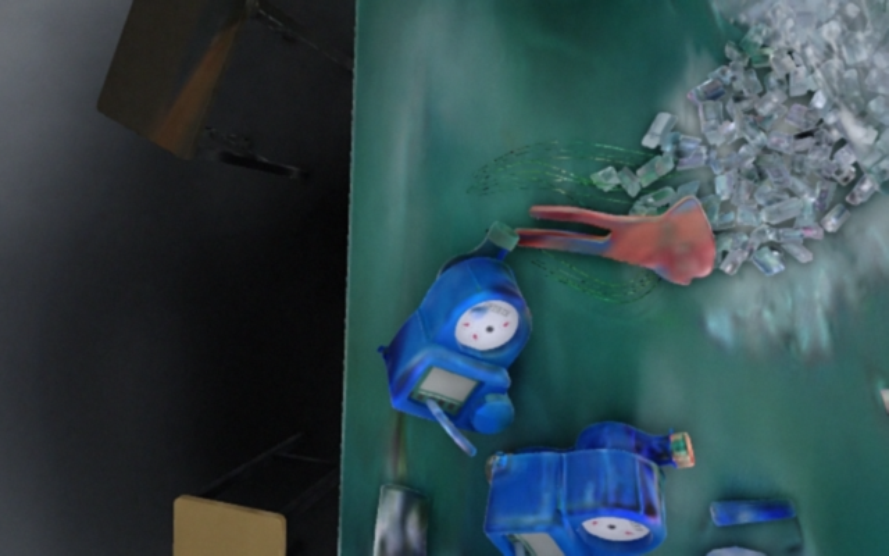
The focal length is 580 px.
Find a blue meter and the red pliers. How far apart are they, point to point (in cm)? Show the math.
Blue meter: at (459, 339), depth ~ 53.2 cm
Red pliers: at (686, 224), depth ~ 52.4 cm
Offset in the image plane ~ 23.0 cm
Depth offset = 53.2 - 52.4 = 0.8 cm
Distance = sqrt(offset in the image plane**2 + depth offset**2) = sqrt(23.0**2 + 0.8**2) = 23.0 cm
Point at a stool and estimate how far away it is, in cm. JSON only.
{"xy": [204, 524], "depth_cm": 111.4}
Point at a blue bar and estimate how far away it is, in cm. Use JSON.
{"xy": [774, 509], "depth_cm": 53.5}
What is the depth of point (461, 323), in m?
0.524
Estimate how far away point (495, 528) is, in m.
0.500
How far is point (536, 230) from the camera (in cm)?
58.5
